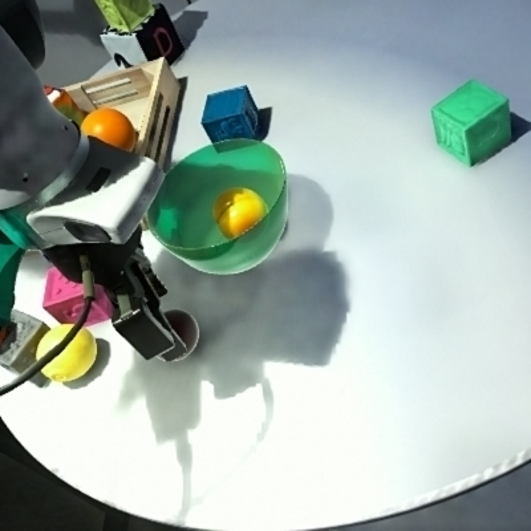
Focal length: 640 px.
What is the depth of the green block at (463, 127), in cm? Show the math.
Actual size ≈ 8.6 cm
Endpoints: (439, 145), (507, 97)
Size in the image = √((507 − 439)² + (145 − 97)²) = 83 px
Distance from the camera = focal length × actual size / size in the image = 640 × 8.6 / 83 = 66.3 cm
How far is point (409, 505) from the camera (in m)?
0.48
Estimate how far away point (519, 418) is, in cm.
48.6
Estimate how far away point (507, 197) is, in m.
0.61
